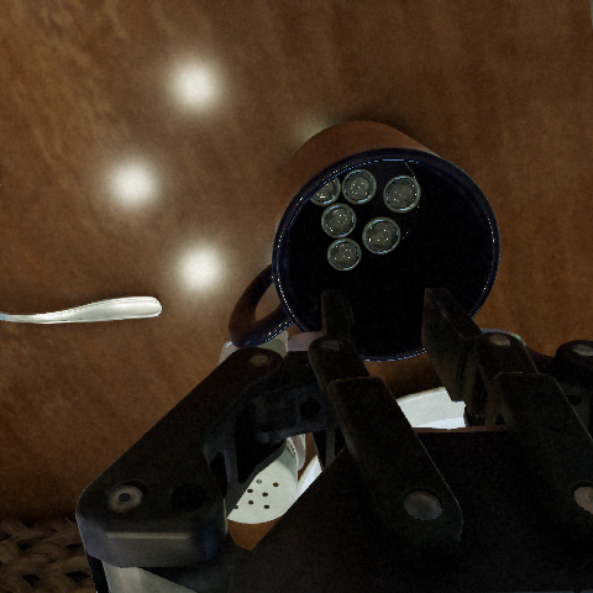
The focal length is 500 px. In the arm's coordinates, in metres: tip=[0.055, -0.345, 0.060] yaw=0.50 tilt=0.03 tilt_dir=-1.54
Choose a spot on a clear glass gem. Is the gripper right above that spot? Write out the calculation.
Clear glass gem: at (332, 216)
Spot straight below the gripper: (351, 228)
Offset right in the picture ≈ -0.010 m
Offset up in the picture ≈ 0.009 m
Picture right, in the arm's axes = (cos(yaw), sin(yaw)) = (cos(0.50), sin(0.50)) = (0.878, 0.479)
Picture up, in the arm's axes = (-sin(yaw), cos(yaw)) = (-0.479, 0.878)
Move = offset right × picture right + offset up × picture up = -0.010 × (0.878, 0.479) + 0.009 × (-0.479, 0.878) = (-0.013, 0.003) m
Goal = tip + move = (0.055, -0.345) + (-0.013, 0.003) = (0.042, -0.342) m
Length of the move = √((-0.013)² + 0.003²) = 0.013 m
Lined up (within 0.02 m)? 0.013 < 0.02, so yes
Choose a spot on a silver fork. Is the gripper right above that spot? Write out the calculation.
Silver fork: at (124, 307)
Spot straight below the gripper: (351, 228)
Offset right in the picture ≈ -0.128 m
Offset up in the picture ≈ -0.045 m
Picture right, in the arm's axes = (cos(yaw), sin(yaw)) = (cos(0.50), sin(0.50)) = (0.878, 0.479)
Picture up, in the arm's axes = (-sin(yaw), cos(yaw)) = (-0.479, 0.878)
Move = offset right × picture right + offset up × picture up = -0.128 × (0.878, 0.479) + (-0.045) × (-0.479, 0.878) = (-0.091, -0.101) m
Goal = tip + move = (0.055, -0.345) + (-0.091, -0.101) = (-0.036, -0.446) m
Length of the move = √((-0.091)² + (-0.101)²) = 0.136 m
Lined up (within 0.02 m)? 0.136 ≥ 0.02, so no
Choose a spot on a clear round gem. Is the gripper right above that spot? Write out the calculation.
Clear round gem: at (399, 192)
Spot straight below the gripper: (351, 228)
Offset right in the picture ≈ 0.023 m
Offset up in the picture ≈ 0.021 m
Picture right, in the arm's axes = (cos(yaw), sin(yaw)) = (cos(0.50), sin(0.50)) = (0.878, 0.479)
Picture up, in the arm's axes = (-sin(yaw), cos(yaw)) = (-0.479, 0.878)
Move = offset right × picture right + offset up × picture up = 0.023 × (0.878, 0.479) + 0.021 × (-0.479, 0.878) = (0.010, 0.029) m
Goal = tip + move = (0.055, -0.345) + (0.010, 0.029) = (0.065, -0.316) m
Length of the move = √(0.010² + 0.029²) = 0.031 m
Lined up (within 0.02 m)? 0.031 ≥ 0.02, so no
